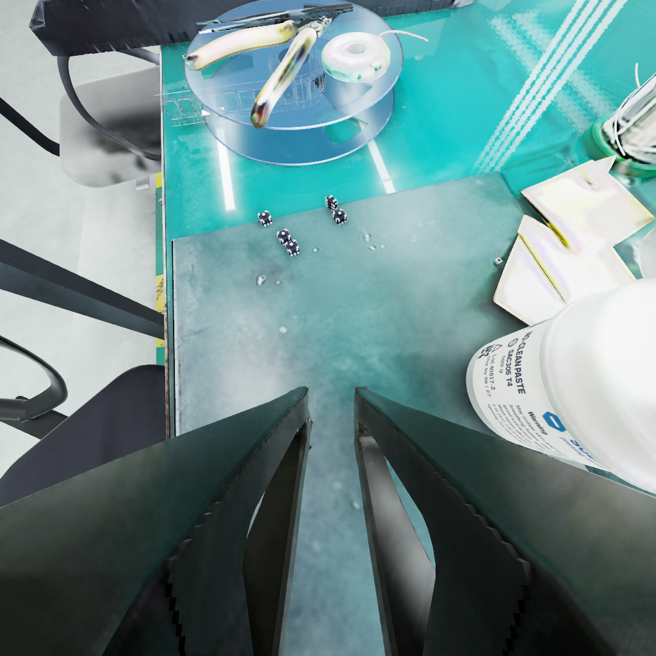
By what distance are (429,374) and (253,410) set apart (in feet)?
0.368

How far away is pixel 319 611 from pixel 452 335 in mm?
153

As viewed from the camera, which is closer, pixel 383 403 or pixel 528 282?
pixel 383 403

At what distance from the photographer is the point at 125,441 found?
1.446ft

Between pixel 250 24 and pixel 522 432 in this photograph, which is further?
pixel 250 24

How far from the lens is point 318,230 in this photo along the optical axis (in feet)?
0.521

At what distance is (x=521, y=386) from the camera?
86 mm

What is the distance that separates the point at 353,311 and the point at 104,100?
4.060 feet

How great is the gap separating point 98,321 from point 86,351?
144 millimetres

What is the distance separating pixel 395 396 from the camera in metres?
0.126

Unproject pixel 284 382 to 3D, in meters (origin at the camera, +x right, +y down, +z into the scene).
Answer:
(-0.025, 0.032, 0.129)

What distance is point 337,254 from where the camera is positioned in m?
0.153

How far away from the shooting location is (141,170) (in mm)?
701

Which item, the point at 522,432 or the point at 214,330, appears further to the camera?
the point at 214,330

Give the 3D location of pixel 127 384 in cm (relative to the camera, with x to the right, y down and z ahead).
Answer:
(-43.6, 12.2, 47.7)

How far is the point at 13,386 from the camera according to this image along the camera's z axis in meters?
0.950

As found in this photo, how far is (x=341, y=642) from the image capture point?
0.097 metres
